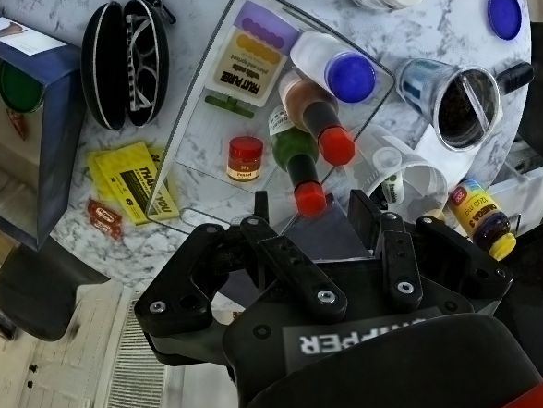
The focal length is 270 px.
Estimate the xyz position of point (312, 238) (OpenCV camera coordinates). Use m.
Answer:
(0.072, 0.059, 0.460)

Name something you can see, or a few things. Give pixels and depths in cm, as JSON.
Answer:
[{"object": "supplement bottle", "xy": [481, 215], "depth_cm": 36.0}]

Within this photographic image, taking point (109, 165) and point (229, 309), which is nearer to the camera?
point (109, 165)

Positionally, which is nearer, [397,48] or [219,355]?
[219,355]

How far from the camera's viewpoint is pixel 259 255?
0.099 m

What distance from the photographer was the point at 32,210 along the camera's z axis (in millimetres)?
355

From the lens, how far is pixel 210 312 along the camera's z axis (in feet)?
0.241

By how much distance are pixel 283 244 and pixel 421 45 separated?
359mm

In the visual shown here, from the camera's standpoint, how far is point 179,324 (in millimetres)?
68

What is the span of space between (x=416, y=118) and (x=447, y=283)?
0.330m

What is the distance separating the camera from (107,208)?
1.369 ft

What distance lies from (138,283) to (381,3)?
68.3 cm

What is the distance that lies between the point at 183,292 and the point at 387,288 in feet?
0.204

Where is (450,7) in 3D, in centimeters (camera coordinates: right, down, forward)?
(25.2, -26.8, 24.2)

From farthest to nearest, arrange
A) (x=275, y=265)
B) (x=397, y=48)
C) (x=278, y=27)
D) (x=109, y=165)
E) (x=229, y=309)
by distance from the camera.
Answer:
(x=229, y=309), (x=109, y=165), (x=397, y=48), (x=278, y=27), (x=275, y=265)

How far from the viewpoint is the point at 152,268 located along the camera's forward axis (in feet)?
1.741

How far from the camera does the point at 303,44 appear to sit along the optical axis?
0.219 meters

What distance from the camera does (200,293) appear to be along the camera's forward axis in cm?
7.6
